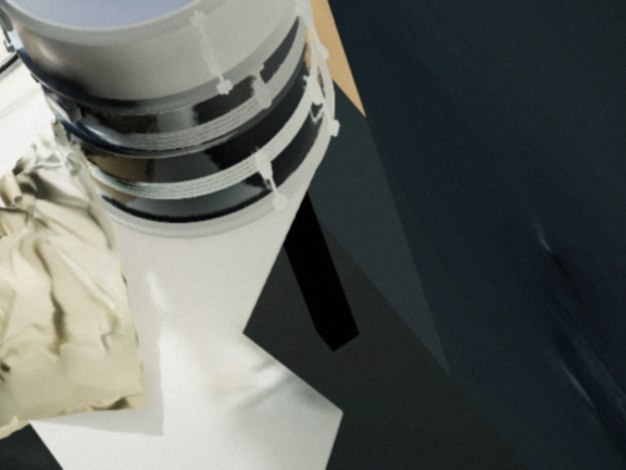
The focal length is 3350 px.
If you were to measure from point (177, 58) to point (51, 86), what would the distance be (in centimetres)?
19.1

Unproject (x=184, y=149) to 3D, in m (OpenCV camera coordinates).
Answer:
(-0.163, -0.108, 4.241)

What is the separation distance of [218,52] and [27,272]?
43.6 centimetres

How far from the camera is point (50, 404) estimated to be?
13.995 feet

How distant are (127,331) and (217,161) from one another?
0.245m

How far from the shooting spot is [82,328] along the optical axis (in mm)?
4272

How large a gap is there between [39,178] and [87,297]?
175 millimetres

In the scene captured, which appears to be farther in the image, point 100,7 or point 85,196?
point 85,196

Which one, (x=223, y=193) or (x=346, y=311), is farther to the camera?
(x=346, y=311)

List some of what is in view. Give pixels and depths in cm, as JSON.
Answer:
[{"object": "crumpled tan cloth", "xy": [40, 350], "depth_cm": 428.3}, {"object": "chrome drum", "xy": [267, 152], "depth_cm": 431.3}]

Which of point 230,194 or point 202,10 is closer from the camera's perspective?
point 202,10

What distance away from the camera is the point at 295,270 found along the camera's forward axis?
16.474ft

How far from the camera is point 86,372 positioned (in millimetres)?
4243

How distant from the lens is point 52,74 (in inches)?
163.54

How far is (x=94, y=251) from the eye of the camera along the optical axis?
4294 millimetres

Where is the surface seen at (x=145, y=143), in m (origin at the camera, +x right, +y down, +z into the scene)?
(-0.212, -0.116, 4.233)

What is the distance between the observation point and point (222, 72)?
411.1 centimetres

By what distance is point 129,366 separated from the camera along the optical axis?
166.50 inches
